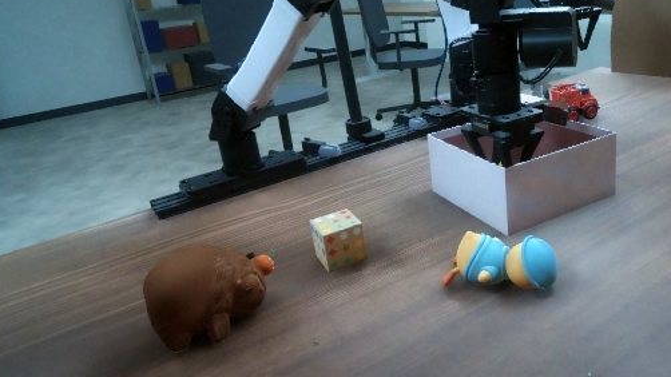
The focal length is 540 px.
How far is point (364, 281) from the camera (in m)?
0.602
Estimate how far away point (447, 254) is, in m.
0.639
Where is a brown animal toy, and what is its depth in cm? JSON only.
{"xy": [175, 314], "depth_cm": 49.8}
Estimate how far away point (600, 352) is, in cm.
45.9
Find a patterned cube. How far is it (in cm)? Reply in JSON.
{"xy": [338, 252], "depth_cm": 62.5}
